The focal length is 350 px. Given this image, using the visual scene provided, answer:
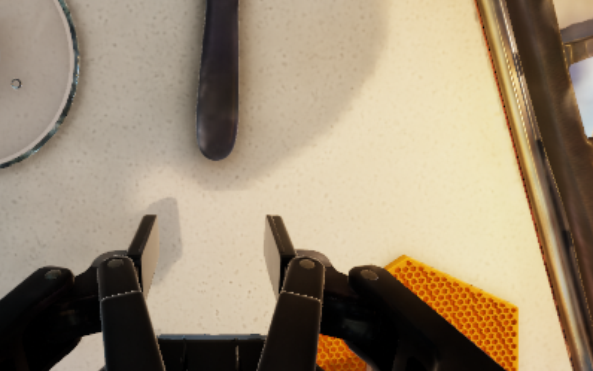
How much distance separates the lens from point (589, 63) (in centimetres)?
34.9

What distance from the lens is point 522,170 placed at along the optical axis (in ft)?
1.04

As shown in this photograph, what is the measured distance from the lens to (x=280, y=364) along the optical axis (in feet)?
0.26

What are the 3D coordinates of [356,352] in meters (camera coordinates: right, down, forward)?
(0.014, 0.053, 0.124)

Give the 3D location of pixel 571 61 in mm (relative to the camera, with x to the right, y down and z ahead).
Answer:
(158, -80, 267)

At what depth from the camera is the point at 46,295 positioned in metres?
0.09

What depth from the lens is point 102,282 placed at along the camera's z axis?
3.80 inches

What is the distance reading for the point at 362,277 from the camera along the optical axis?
0.394 ft

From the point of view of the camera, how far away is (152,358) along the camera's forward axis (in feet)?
0.24

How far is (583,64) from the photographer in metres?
0.35

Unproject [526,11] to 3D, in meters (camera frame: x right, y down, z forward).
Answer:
(0.134, -0.114, 0.263)

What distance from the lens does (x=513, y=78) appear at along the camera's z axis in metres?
0.29

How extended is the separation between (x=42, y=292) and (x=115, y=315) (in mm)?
30
